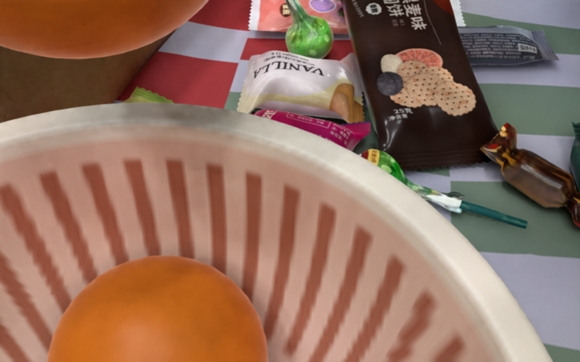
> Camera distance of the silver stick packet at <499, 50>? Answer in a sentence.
Seen from the camera, the silver stick packet at <499, 50> lies at a depth of 29.7 cm.
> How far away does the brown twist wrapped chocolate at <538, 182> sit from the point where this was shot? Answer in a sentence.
In this image, the depth of the brown twist wrapped chocolate at <538, 182> is roughly 23.6 cm.
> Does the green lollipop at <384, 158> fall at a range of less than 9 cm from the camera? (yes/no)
No.
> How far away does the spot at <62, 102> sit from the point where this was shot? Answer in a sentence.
Along the camera's viewing axis, the spot at <62, 102> is 25.1 cm out.
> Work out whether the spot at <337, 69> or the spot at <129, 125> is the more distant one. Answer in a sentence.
Of the pair the spot at <337, 69> and the spot at <129, 125>, the one farther out is the spot at <337, 69>.
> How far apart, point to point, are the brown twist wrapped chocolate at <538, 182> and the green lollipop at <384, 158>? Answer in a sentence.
Measured point to point, the brown twist wrapped chocolate at <538, 182> and the green lollipop at <384, 158> are 6.4 cm apart.
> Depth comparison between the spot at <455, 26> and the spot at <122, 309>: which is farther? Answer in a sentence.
Depth comparison of the spot at <455, 26> and the spot at <122, 309>: the farther is the spot at <455, 26>.
